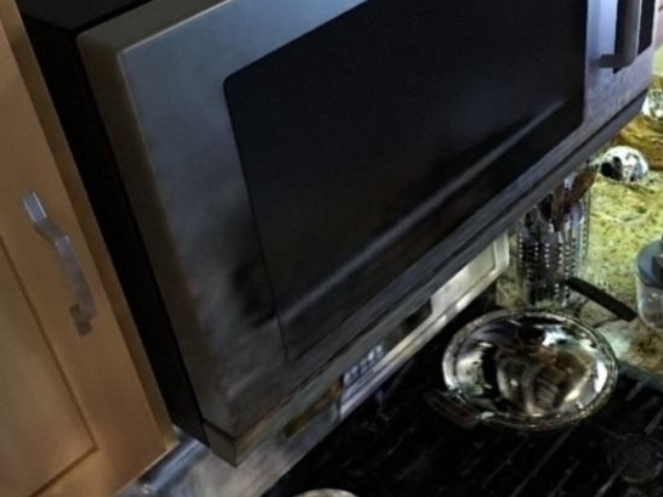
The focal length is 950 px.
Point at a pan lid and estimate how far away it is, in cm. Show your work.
Pixel: (523, 354)
Edges: (442, 368), (615, 368)
Size in the image = 615 − 442 = 173 px
Physical size ≈ 27.3 cm
Depth = focal length × physical size ÷ size in the image = 950 × 27.3 ÷ 173 = 149.9 cm
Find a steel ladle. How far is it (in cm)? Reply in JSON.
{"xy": [627, 161], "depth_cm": 165.9}
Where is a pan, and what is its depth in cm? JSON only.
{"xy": [624, 311], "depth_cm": 152.9}
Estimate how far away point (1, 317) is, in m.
0.68
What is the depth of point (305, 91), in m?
0.73
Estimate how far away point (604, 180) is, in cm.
203.4
